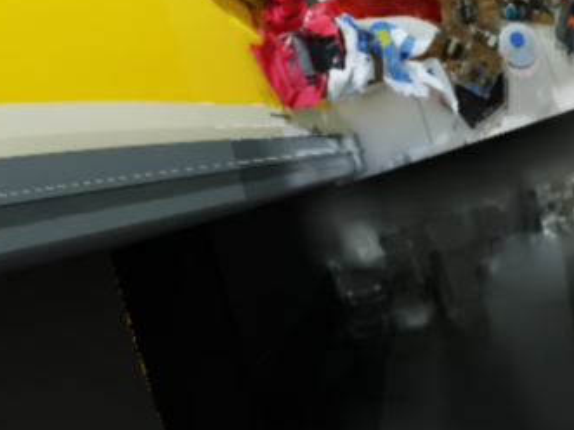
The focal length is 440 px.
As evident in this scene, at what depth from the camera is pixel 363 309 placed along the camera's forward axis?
65.59 inches

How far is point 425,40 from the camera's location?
1.033 meters

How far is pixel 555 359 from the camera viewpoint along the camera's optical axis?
4.184ft

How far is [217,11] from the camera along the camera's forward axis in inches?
39.93

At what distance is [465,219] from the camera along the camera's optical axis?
1.400 meters

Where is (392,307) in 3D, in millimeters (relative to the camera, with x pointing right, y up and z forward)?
(401, -342, 1597)

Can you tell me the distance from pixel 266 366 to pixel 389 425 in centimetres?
64.0

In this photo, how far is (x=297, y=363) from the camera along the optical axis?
1.881 m

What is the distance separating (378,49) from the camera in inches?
42.68

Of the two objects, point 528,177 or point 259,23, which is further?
point 528,177

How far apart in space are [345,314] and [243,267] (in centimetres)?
52.3

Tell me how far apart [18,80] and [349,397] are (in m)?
1.694

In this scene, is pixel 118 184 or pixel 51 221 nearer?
pixel 51 221

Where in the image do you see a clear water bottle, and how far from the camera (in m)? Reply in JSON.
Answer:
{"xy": [517, 58], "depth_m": 0.801}

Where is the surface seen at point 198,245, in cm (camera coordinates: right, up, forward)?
(-42.6, -14.8, 209.8)

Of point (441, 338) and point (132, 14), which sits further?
point (441, 338)

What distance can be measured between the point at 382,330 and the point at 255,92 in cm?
103.8

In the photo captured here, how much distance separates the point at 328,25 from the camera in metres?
1.093

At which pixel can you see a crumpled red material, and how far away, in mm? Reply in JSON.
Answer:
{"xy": [316, 19], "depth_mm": 1111}
